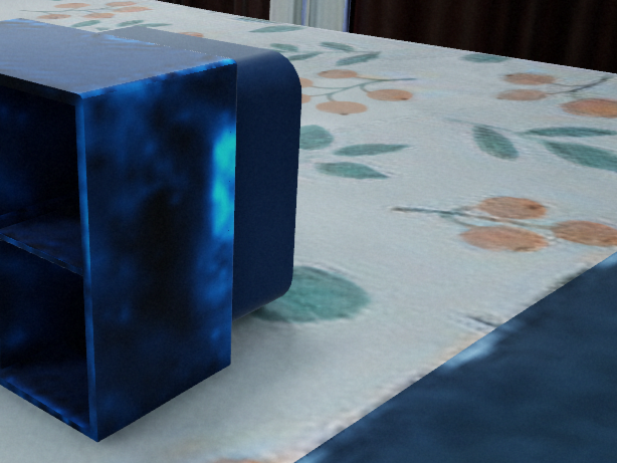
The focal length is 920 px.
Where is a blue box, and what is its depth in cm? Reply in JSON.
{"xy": [100, 220], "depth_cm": 14.8}
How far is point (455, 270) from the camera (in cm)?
22.6
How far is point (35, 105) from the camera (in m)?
0.171
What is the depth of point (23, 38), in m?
0.179
